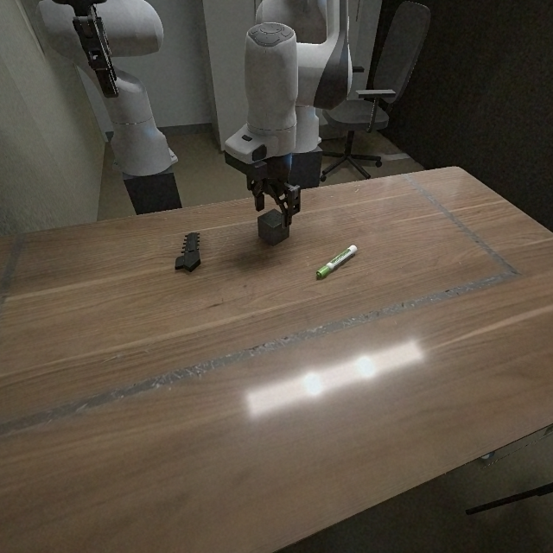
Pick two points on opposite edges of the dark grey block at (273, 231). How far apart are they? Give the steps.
Actual size ≈ 7.7 cm
Edge pixels: (263, 213), (280, 242)
Size in pixels = √((280 - 263)² + (242 - 213)²) = 34 px
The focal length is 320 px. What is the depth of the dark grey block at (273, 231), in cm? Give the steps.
Depth = focal length · actual size / size in pixels = 320 · 7.7 / 34 = 72.5 cm
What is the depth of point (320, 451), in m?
0.442
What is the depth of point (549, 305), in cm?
64.7
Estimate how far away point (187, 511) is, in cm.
38.9
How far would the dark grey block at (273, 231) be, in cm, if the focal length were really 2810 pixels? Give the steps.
Depth = focal length · actual size / size in pixels = 2810 · 7.7 / 34 = 636.4 cm
